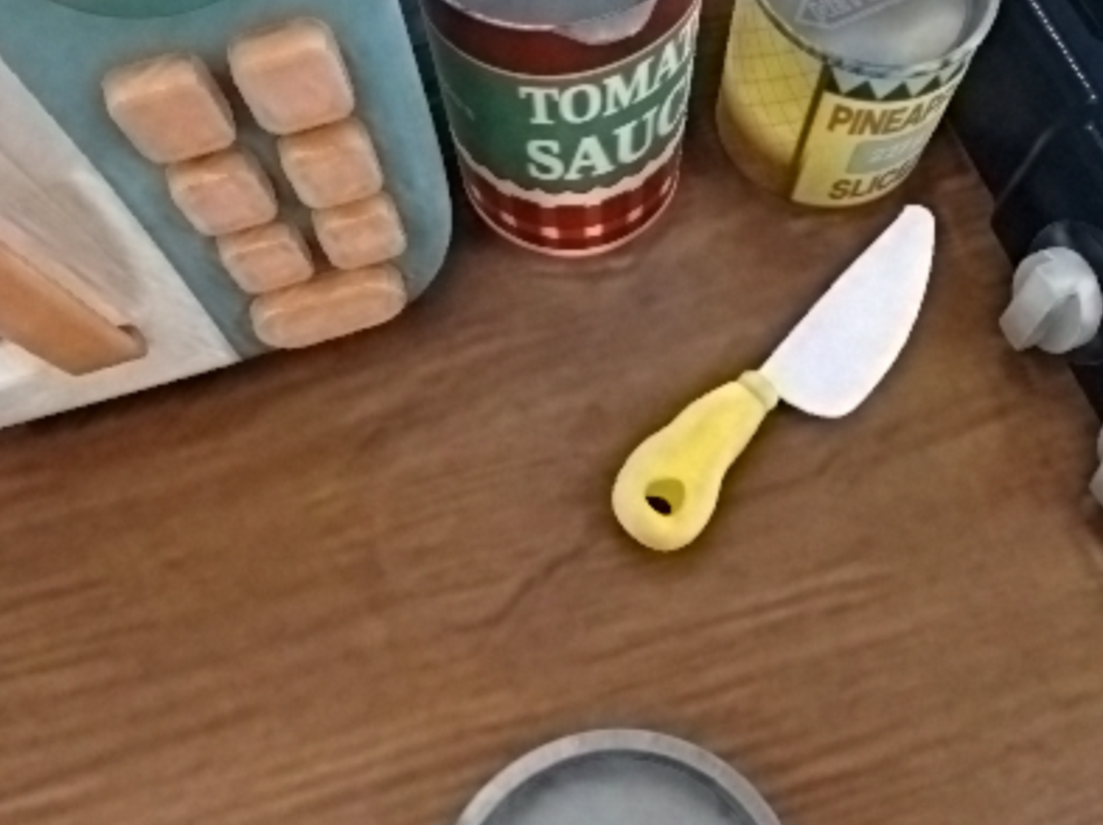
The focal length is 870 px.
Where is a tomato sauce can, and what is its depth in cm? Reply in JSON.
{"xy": [540, 178], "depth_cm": 21.7}
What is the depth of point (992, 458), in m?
0.236
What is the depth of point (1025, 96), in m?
0.234
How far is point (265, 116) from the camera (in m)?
0.151
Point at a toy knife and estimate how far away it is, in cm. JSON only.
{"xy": [863, 321], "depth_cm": 24.2}
